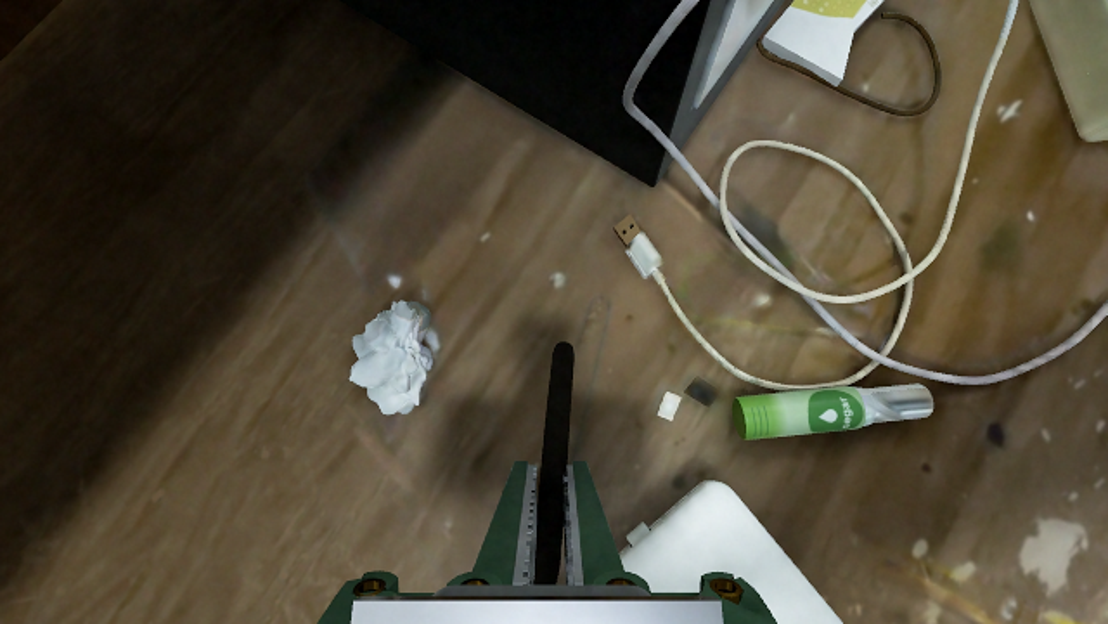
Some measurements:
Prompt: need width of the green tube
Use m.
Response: 0.02 metres

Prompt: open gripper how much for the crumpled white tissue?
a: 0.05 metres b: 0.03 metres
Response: b

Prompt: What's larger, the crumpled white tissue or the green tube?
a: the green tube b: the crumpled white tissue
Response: a

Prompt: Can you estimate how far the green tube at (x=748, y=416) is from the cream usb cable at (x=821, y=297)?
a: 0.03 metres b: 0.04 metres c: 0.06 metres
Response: c

